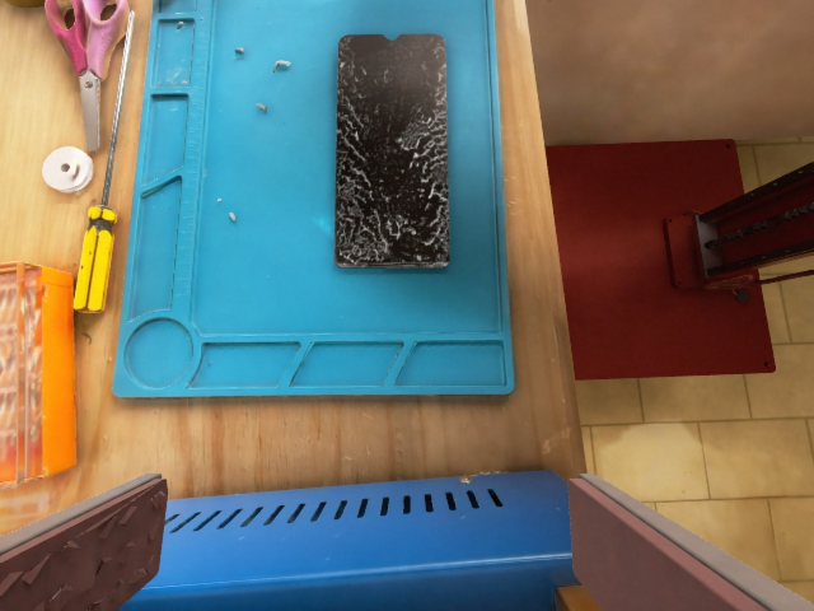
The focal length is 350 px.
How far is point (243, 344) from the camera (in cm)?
21.3
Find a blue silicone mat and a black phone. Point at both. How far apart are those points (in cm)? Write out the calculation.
Blue silicone mat: pixel (197, 117), depth ~ 23.2 cm
Black phone: pixel (402, 190), depth ~ 22.3 cm
Offset across the image ~ 14.6 cm
Depth offset = 23.2 - 22.3 = 0.9 cm
Total distance = sqrt(offset across the image**2 + depth offset**2) = sqrt(14.6**2 + 0.9**2) = 14.6 cm
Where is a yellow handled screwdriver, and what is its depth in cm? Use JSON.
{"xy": [85, 295], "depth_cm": 20.8}
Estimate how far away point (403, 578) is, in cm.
11.5
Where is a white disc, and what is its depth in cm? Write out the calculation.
Pixel: (61, 164)
Opposite edges: (58, 189), (78, 149)
Size in the image = sqrt((78 - 58)**2 + (189 - 149)**2) = 45 px
Real size ~ 3.0 cm
Depth = focal length * real size / size in the image = 350 * 3.0 / 45 = 23.3 cm
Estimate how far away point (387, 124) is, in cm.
22.8
